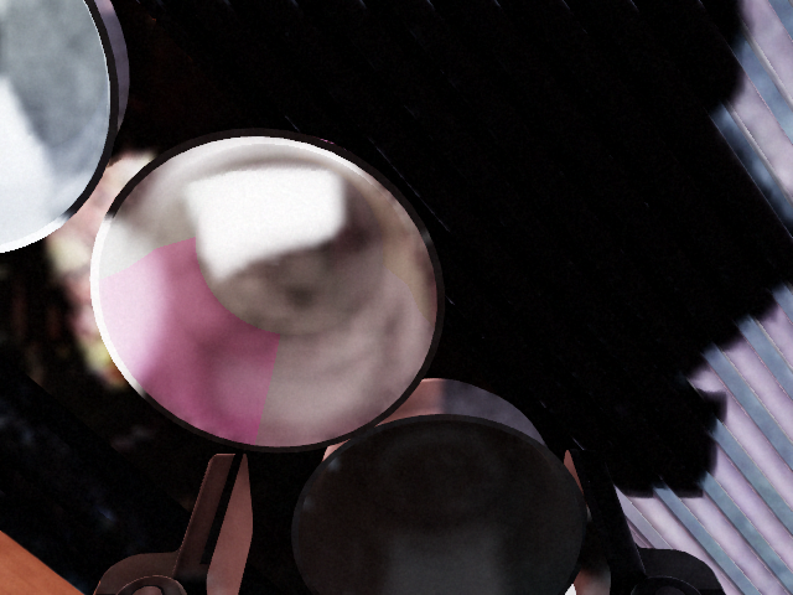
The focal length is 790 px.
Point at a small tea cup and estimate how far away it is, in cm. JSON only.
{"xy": [233, 228], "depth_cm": 15.3}
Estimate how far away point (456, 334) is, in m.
0.17
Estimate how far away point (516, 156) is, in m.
0.15
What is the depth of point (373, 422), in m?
0.14
